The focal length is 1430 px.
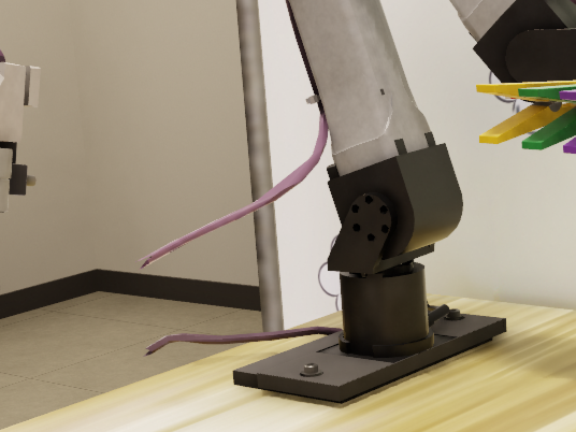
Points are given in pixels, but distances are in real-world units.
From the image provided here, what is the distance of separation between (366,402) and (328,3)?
0.281m

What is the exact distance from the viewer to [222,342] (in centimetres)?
111.5

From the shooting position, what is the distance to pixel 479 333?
109.7 centimetres

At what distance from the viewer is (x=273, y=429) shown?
3.073 feet

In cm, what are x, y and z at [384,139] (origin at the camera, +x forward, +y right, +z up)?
(100.6, 6.6, 5.3)

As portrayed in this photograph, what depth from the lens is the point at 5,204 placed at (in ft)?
1.663

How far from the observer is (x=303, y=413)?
3.173ft

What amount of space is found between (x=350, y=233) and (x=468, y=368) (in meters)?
0.133

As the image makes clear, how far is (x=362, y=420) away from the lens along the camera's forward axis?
3.092 ft

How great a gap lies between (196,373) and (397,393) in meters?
0.170

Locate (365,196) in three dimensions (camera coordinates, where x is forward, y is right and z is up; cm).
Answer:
(100.8, 5.4, 1.4)

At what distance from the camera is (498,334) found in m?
1.116

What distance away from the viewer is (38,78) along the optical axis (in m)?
0.529

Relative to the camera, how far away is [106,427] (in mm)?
965

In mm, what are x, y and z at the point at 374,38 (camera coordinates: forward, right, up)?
(1023, 60, 125)
